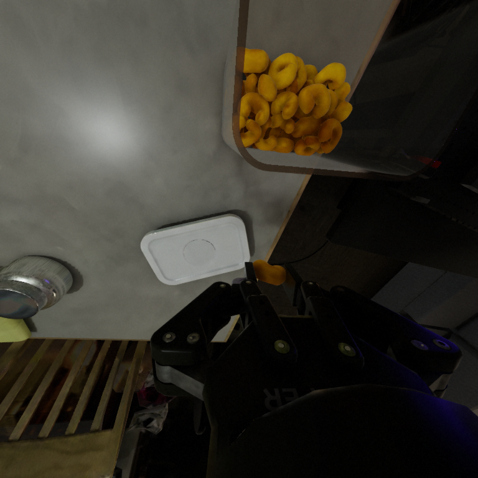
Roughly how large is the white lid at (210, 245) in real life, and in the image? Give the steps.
Physical size ≈ 15.9 cm
Edge pixels: (148, 261), (246, 237)
Apparent size = √((246 − 148)² + (261 − 237)²) = 101 px
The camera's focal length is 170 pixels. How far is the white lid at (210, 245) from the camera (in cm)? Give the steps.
Depth = focal length × physical size / apparent size = 170 × 15.9 / 101 = 26.8 cm
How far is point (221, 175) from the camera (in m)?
0.255
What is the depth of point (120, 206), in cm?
25.3
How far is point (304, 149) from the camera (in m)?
0.223
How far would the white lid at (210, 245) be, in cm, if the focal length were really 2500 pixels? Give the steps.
Depth = focal length × physical size / apparent size = 2500 × 15.9 / 101 = 393.6 cm
